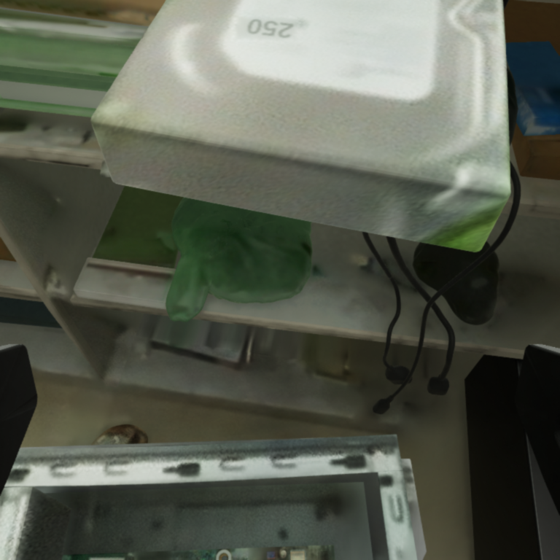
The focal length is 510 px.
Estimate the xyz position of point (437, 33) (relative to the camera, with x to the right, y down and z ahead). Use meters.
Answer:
(0.041, -0.064, 0.131)

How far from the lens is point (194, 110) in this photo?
115 mm

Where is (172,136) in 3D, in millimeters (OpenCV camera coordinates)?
(-24, -31, 111)

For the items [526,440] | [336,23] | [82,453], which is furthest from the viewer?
[526,440]

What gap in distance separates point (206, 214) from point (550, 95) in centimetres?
41.3

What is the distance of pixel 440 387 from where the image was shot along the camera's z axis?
0.716 meters

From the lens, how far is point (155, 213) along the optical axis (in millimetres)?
755

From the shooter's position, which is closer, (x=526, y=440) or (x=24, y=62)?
(x=24, y=62)

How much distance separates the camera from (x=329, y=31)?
0.132 meters

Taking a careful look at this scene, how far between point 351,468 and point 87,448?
15.5 centimetres

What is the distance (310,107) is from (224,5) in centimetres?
5.0

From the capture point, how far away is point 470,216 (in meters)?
0.107

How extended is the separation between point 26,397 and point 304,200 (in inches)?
2.82

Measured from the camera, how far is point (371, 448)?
0.301 m

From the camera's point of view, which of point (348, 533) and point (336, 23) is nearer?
point (336, 23)

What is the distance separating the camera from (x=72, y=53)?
14.96 inches

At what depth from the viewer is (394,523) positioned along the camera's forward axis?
10.94 inches
